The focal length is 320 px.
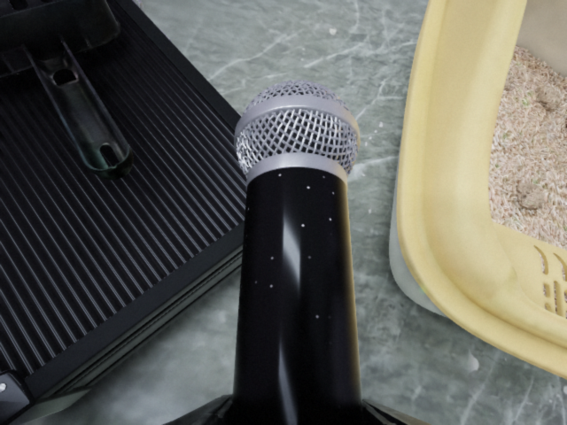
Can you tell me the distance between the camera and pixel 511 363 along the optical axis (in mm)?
242

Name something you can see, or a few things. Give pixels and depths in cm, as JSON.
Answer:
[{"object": "black microphone", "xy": [292, 314], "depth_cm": 8.7}, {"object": "black slotted litter scoop", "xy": [29, 33], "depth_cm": 19.4}]

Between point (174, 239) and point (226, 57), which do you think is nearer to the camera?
point (174, 239)

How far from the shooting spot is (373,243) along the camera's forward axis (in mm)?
267

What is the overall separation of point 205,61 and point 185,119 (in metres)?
0.136

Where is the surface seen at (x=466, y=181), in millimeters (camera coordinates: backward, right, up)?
(-172, 99, 17)

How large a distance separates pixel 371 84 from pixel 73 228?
30.4 cm

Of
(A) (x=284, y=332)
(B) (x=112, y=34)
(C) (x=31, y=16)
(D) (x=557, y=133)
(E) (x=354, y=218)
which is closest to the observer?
(A) (x=284, y=332)

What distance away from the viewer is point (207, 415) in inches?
2.59

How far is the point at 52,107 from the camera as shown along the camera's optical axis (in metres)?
0.209

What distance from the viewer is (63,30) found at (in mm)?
202

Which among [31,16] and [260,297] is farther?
[31,16]

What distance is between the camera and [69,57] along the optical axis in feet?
0.664

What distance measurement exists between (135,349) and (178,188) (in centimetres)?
11.1

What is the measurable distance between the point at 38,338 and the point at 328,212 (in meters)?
0.160

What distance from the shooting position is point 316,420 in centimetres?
7.8

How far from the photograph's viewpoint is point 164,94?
0.738 feet

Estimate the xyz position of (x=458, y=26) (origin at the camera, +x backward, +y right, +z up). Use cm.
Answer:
(-22.2, 12.3, 13.1)
